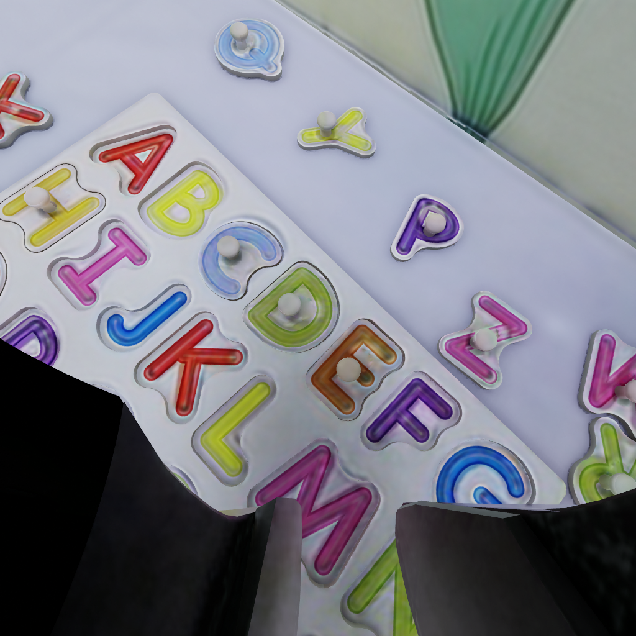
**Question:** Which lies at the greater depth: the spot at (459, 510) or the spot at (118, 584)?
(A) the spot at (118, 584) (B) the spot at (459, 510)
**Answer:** (B) the spot at (459, 510)

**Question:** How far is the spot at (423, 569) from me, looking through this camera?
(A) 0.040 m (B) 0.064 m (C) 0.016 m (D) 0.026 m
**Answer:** (B) 0.064 m

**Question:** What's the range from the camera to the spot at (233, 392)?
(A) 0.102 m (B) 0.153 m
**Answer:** (B) 0.153 m

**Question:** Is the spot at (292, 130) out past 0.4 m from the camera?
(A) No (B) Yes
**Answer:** (A) No

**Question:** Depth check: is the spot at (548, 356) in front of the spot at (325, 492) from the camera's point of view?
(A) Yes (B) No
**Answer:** (B) No

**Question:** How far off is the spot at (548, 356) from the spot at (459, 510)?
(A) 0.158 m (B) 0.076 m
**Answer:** (A) 0.158 m

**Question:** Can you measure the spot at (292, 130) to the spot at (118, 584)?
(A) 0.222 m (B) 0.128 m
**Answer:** (A) 0.222 m

